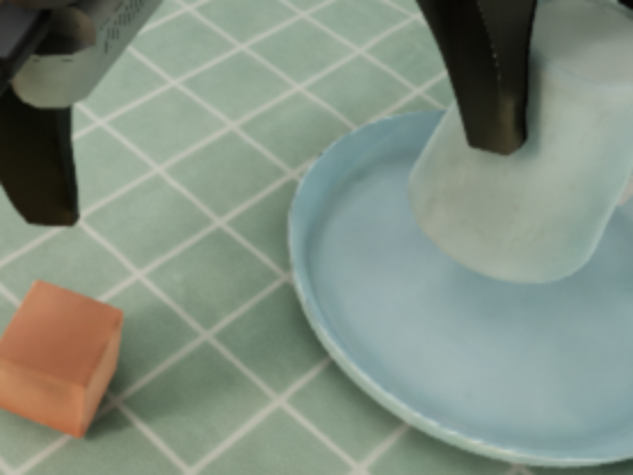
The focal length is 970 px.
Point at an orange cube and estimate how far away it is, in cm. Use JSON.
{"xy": [71, 366], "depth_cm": 32.0}
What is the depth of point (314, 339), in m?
0.382
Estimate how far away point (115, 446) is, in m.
0.343
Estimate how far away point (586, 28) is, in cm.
32.1
